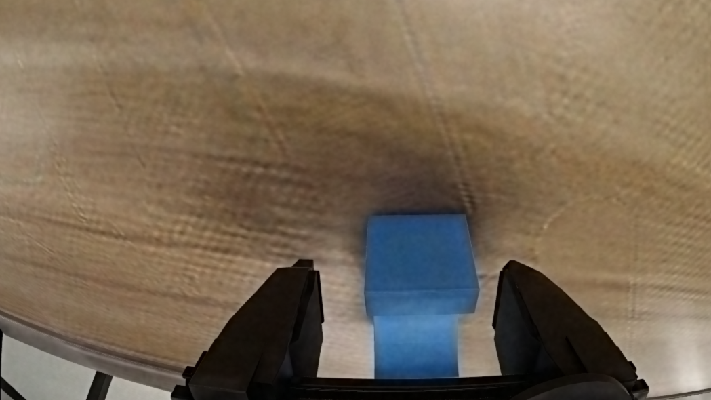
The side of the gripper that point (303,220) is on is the left.
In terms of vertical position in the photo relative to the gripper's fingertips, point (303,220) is further up.
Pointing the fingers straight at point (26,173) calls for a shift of 14.1 cm to the left and 3.9 cm up.
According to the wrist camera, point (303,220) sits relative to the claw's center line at 1.7 cm up.
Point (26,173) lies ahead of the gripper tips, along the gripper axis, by 0.8 cm.
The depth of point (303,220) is 12.5 cm.
